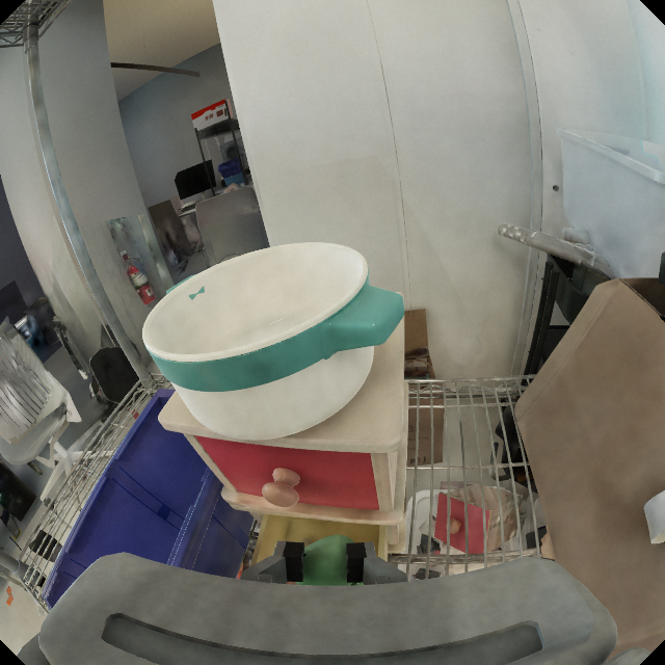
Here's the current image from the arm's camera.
Question: How far does the white pot at x=210, y=340 lie from the point of view of this shot? In millimetres, please.
Answer: approximately 212 millimetres

Question: How far does the spot at x=435, y=477 lie from the point of view of this shot? In millimetres, please.
Answer: approximately 1018 millimetres

Question: How far does the spot at x=319, y=350 lie from the point of view of this shot? In millimetres, please.
Answer: approximately 123 millimetres

Question: How far does the spot at x=481, y=580 lie from the point of view of this shot? In millimetres, please.
Answer: approximately 85 millimetres

Question: How far does the spot at x=588, y=327 lie from the point of view of this shot? In millimetres, please.
Answer: approximately 267 millimetres

Question: How far does the spot at x=134, y=466 lie from the point of view of this shot? In millimetres, please.
Answer: approximately 273 millimetres

Question: How much is the distance from the spot at x=319, y=350 to the white pot at x=210, y=340? In millimetres, please.
Answer: approximately 122 millimetres

Question: Please report the distance between the lens and the spot at x=65, y=195. In millimetres, please.
Answer: approximately 377 millimetres

